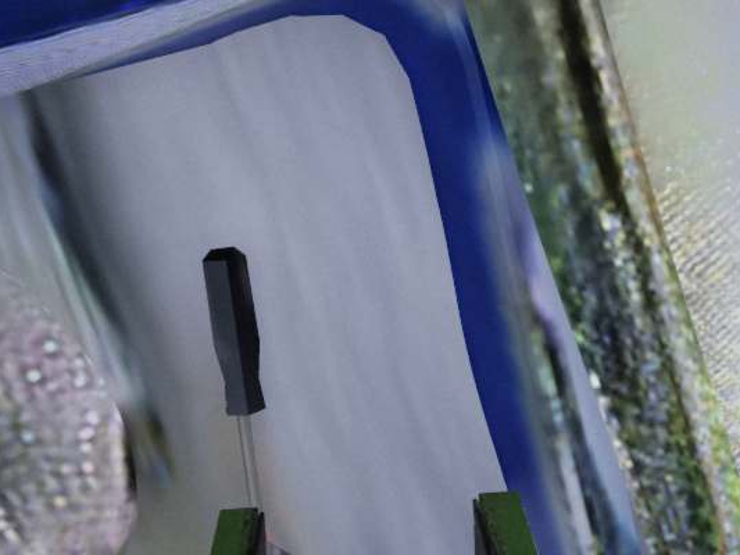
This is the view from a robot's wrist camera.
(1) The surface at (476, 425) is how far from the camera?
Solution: Close to 22.1 cm.
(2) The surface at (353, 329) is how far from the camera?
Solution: Close to 24.5 cm.
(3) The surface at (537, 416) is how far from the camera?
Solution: Close to 18.2 cm.
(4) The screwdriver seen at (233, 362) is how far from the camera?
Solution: Close to 24.7 cm.
